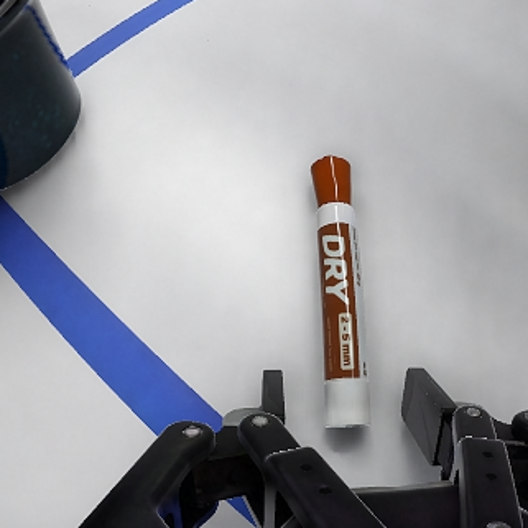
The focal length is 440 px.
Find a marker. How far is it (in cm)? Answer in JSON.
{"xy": [339, 365], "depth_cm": 15.9}
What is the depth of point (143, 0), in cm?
25.4
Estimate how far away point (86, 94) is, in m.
0.23
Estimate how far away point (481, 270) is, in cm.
18.6
